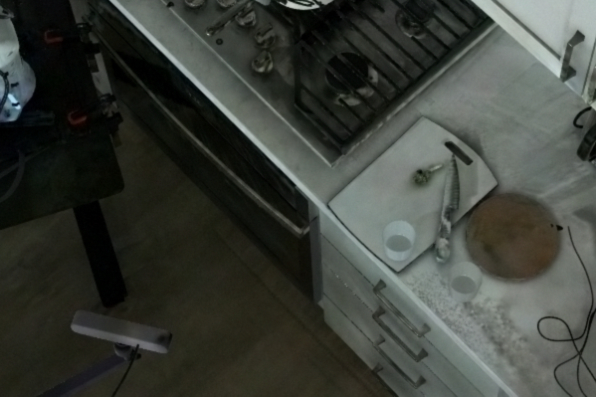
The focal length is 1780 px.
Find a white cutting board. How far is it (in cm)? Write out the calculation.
Pixel: (427, 144)
Opposite edges: (359, 242), (467, 144)
Size in pixels = √((467 - 359)² + (242 - 144)²) = 146 px
Actual size ≈ 31.2 cm
Distance = focal length × actual size / size in pixels = 1780 × 31.2 / 146 = 380.4 cm
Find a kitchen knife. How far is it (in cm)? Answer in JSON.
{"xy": [442, 235], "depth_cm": 358.8}
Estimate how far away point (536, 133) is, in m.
3.718
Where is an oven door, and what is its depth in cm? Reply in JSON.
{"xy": [152, 116], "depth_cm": 438.3}
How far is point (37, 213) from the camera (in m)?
3.888
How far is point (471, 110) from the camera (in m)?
3.748
